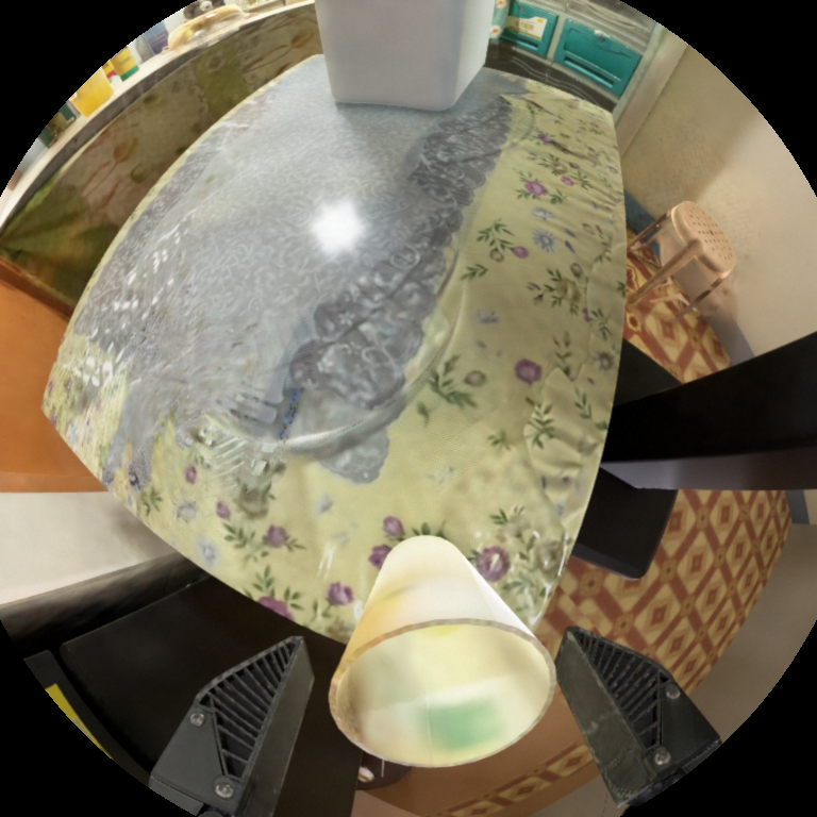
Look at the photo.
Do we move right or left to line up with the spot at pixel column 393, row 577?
left
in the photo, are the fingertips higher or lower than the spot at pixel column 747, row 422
Lower
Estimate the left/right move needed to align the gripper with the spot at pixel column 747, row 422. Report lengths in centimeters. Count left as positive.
-42.4
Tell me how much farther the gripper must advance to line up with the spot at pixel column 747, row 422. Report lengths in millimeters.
137
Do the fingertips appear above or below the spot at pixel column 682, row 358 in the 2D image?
Below
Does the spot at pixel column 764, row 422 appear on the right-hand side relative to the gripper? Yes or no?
Yes
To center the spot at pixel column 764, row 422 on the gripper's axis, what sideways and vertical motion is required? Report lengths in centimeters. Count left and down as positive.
(-42.2, -6.3)
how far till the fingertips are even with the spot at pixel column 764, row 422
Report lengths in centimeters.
10.7
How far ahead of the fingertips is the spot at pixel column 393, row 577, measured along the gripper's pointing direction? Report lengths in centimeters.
1.3
